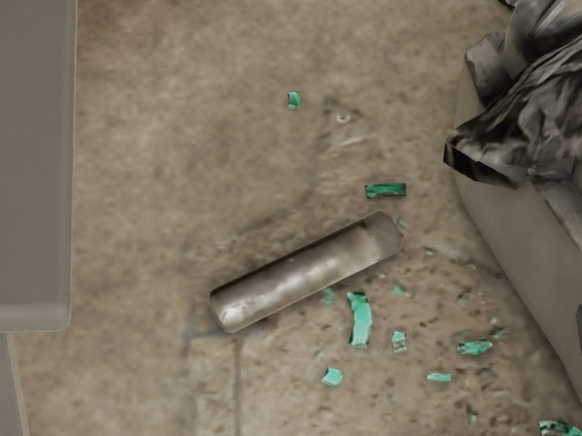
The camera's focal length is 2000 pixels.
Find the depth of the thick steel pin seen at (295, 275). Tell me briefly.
Looks like 1.48 m.
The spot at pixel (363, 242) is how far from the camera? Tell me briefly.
Around 1.50 m.
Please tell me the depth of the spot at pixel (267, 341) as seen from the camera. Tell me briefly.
Depth: 1.49 m.
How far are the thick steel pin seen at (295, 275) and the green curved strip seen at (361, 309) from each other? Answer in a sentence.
The distance is about 0.06 m.
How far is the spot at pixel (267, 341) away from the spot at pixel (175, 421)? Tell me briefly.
About 0.10 m apart.
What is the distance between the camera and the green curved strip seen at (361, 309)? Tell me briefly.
Somewhere near 1.50 m.
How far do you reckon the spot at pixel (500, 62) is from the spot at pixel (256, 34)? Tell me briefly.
Roughly 0.27 m.
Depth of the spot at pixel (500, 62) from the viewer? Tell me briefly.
1.46 m.
